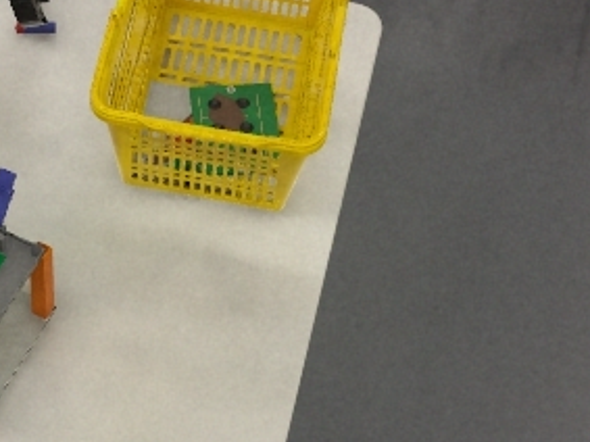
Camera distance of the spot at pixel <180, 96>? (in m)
~2.07 m
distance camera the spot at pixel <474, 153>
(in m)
~2.91 m
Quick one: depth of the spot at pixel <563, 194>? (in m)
~2.89 m
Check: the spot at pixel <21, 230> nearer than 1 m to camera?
no
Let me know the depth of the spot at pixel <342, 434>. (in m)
~2.61 m
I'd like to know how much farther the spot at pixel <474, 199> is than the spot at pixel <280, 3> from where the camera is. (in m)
~0.74 m
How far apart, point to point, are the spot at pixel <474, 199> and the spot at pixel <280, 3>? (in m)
~0.83 m
